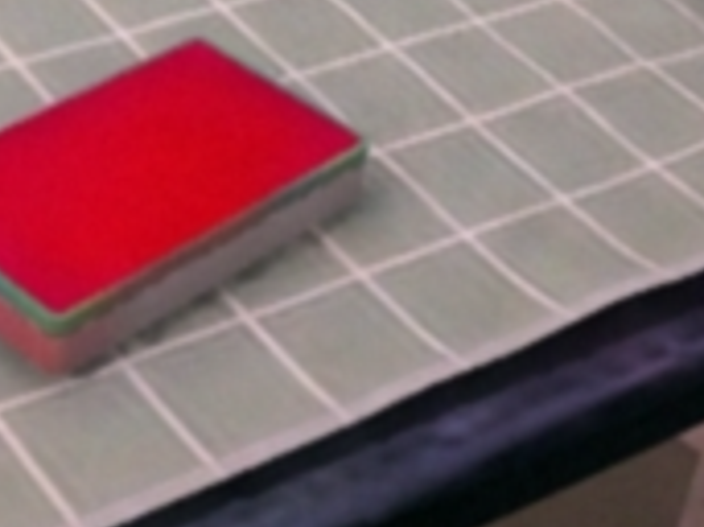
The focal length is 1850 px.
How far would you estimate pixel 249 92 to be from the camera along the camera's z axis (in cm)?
58.0

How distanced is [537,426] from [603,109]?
153mm

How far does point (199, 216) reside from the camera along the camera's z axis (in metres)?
0.53

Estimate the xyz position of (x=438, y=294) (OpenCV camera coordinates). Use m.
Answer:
(0.025, 0.009, 0.544)

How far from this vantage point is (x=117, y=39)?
0.63 metres

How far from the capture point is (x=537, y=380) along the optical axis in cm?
52.8

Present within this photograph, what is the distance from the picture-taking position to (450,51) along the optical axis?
0.65 meters

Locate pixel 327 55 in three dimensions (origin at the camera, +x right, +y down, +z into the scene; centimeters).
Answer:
(-0.8, -7.2, 63.7)

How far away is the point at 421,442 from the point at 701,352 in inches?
3.78

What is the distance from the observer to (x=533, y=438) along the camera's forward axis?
510 millimetres

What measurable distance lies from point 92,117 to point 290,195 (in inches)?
2.62

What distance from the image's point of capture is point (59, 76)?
0.61 metres

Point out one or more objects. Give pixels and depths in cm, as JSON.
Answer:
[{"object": "red flat box", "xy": [158, 154], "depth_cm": 55.0}]

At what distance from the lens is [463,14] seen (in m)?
0.67

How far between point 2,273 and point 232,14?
18.1 centimetres
